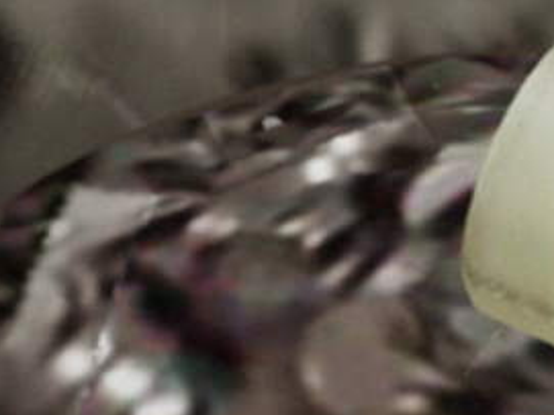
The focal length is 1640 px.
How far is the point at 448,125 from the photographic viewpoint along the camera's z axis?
0.727ft

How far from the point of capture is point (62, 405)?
0.589 ft

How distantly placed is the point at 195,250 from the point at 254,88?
0.124ft

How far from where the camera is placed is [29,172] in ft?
0.70

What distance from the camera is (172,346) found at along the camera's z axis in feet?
0.61

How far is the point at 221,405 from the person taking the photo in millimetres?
178

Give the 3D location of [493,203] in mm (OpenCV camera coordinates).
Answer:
(22, 0, 166)

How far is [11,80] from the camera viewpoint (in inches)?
7.96

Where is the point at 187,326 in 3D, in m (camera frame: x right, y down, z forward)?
(-0.010, 0.014, 0.187)

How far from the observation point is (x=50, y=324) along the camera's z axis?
0.627 ft

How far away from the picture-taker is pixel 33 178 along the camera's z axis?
0.21m

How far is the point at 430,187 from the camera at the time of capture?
8.14 inches

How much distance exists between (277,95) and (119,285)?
0.05 m

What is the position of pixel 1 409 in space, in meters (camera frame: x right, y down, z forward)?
(-0.030, 0.022, 0.181)
